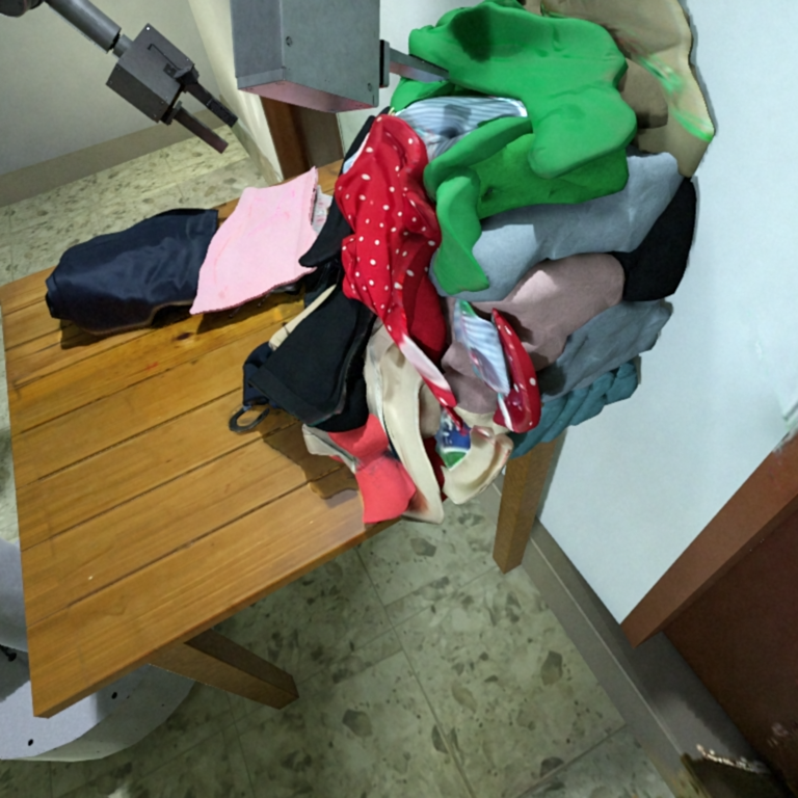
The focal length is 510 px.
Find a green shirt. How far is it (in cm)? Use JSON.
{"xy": [554, 71], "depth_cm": 42.9}
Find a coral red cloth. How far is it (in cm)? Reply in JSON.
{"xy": [372, 463], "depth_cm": 61.9}
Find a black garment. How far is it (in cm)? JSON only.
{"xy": [304, 361], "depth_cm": 63.0}
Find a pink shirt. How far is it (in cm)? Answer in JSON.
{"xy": [267, 249], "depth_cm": 87.0}
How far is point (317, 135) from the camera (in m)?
1.841
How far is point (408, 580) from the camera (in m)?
1.345
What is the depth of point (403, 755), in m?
1.127
